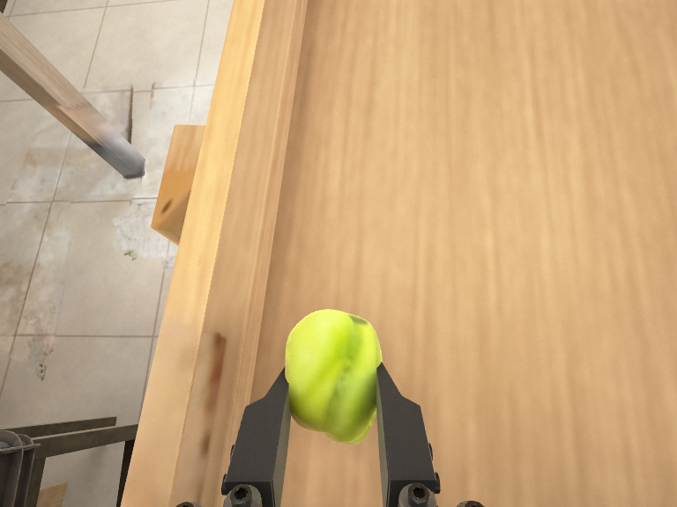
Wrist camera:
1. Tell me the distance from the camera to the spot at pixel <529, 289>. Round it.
That's 22 cm.
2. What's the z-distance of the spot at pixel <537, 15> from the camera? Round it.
Roughly 28 cm from the viewpoint.
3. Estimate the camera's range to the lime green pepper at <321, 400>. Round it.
It's 14 cm away.
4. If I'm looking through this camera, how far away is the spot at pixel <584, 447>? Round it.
I'd estimate 19 cm.
